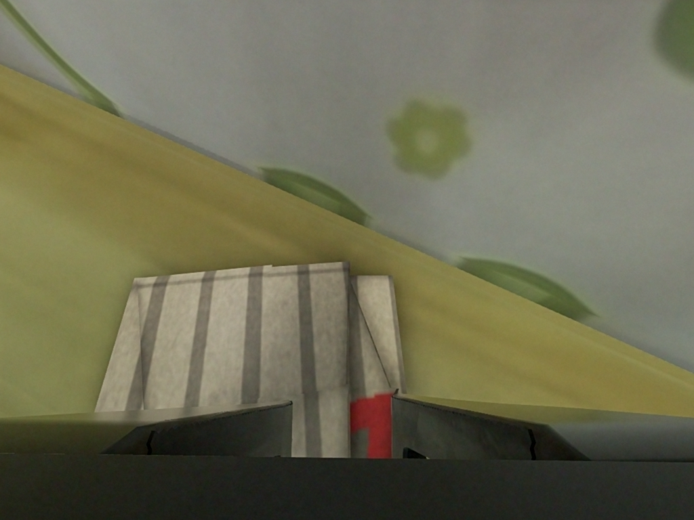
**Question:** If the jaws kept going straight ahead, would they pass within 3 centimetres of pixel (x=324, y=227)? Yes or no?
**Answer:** no

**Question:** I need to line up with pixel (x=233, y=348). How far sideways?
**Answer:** 5.4 centimetres left to line up with pixel (x=233, y=348).

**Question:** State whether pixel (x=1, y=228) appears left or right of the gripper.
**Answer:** For pixel (x=1, y=228), it's left.

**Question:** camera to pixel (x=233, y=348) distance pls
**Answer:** Maybe 15.4 centimetres.

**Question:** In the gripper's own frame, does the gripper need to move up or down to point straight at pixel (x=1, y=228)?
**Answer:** Move the gripper up.

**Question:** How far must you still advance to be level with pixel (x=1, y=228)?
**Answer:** Pixel (x=1, y=228) is 10.2 centimetres ahead.

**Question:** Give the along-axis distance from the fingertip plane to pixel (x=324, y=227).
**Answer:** Approx. 12.5 centimetres.

